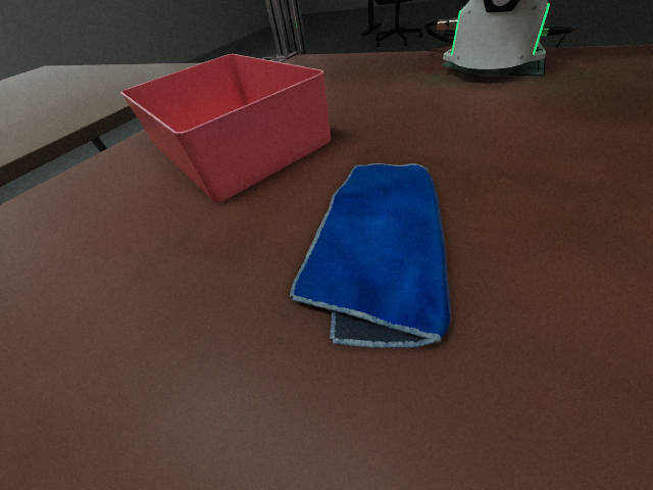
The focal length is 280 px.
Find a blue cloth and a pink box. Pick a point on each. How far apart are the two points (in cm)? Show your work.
Blue cloth: at (355, 278), depth ≈ 26.8 cm
Pink box: at (245, 103), depth ≈ 66.7 cm
Difference in the image plane ≈ 42.3 cm
Depth difference = 66.7 - 26.8 = 39.9 cm
Distance = √(difference in the image plane² + depth difference²) = √(42.3² + 39.9²) = 58.1 cm
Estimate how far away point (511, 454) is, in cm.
17.6
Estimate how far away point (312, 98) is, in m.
0.424
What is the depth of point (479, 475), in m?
0.172
